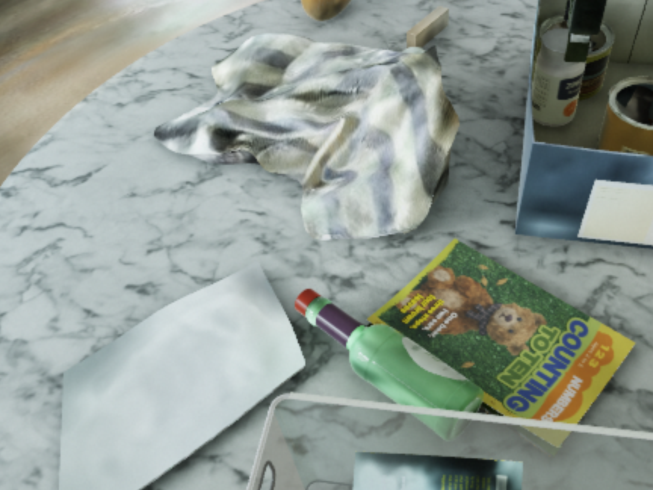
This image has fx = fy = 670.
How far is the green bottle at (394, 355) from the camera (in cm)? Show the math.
Actual size ≈ 4.6 cm
Edge pixels: (375, 385), (407, 337)
Size in pixels = sqrt((407 - 375)^2 + (385 - 337)^2) = 58 px
Distance = focal length * actual size / size in pixels = 670 * 4.6 / 58 = 53.1 cm
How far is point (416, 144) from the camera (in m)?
0.665
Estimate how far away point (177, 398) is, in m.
0.541
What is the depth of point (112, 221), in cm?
68.6
